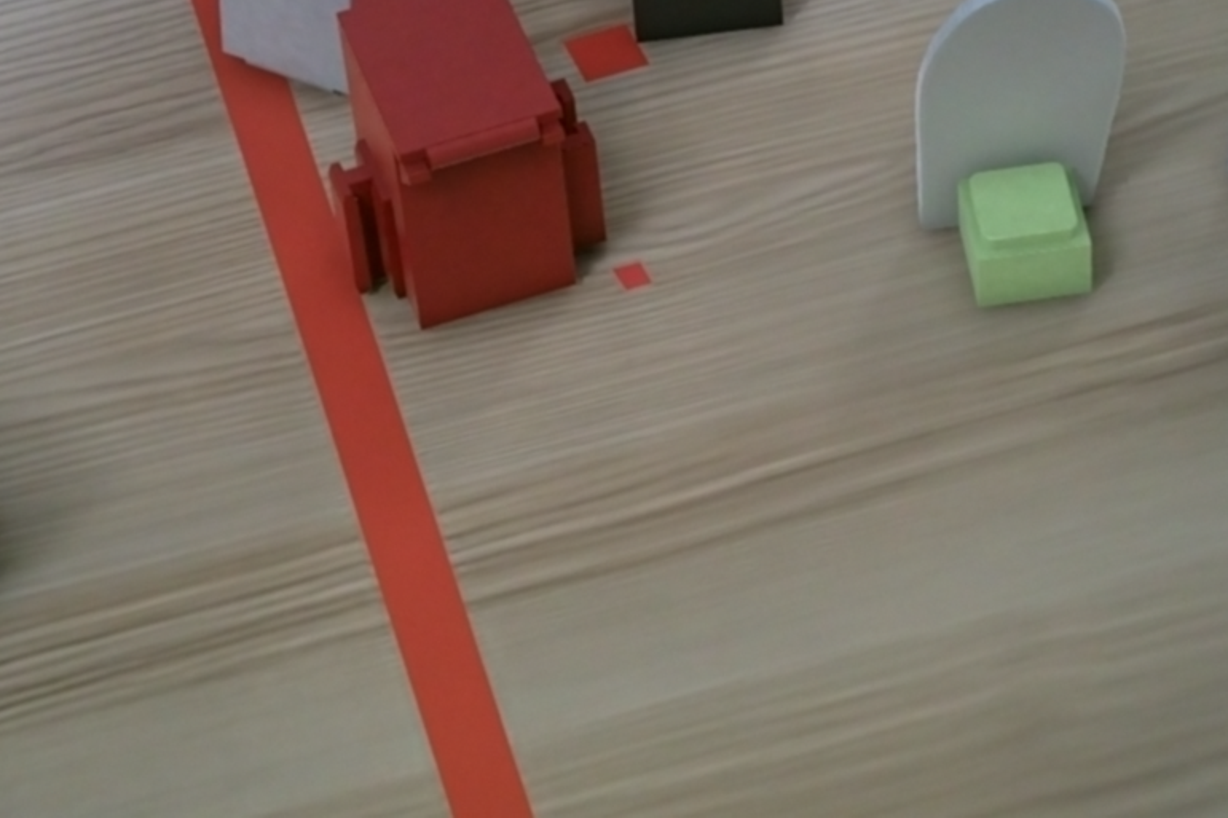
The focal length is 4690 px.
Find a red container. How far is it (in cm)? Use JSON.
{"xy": [507, 198], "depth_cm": 128.9}
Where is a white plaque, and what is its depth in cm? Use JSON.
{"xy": [978, 104], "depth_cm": 128.7}
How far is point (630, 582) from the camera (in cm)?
124.3
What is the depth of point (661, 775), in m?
1.197
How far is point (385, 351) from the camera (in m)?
1.310
